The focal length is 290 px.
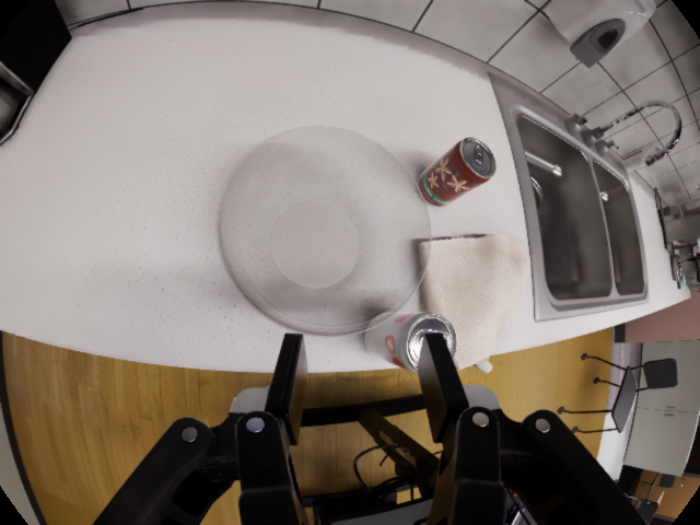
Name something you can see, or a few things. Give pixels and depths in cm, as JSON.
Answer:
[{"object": "faucet", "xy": [651, 161], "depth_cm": 35.3}, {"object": "dispenser", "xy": [593, 51], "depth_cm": 29.0}, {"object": "translucent bowl", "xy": [293, 222], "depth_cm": 32.2}, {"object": "red can", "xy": [473, 165], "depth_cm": 28.7}]

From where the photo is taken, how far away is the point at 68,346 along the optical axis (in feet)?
0.71

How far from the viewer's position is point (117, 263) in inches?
10.09

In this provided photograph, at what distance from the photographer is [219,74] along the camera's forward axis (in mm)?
327

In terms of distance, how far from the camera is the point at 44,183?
22.7 centimetres

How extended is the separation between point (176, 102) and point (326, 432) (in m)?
1.25

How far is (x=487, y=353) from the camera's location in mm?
327

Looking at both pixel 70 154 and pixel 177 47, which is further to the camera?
pixel 177 47

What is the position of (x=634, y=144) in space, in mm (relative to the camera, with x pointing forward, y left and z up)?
(629, -1080, 446)

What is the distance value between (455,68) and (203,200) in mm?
538

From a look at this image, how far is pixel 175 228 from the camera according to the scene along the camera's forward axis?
0.28 m

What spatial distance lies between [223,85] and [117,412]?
4.397ft

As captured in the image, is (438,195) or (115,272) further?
(438,195)

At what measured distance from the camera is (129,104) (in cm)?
28.2

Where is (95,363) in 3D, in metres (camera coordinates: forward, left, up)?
(0.846, 1.115, -0.443)

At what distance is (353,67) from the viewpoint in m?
0.39

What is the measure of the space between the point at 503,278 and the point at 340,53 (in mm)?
433

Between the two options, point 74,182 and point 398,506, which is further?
point 398,506
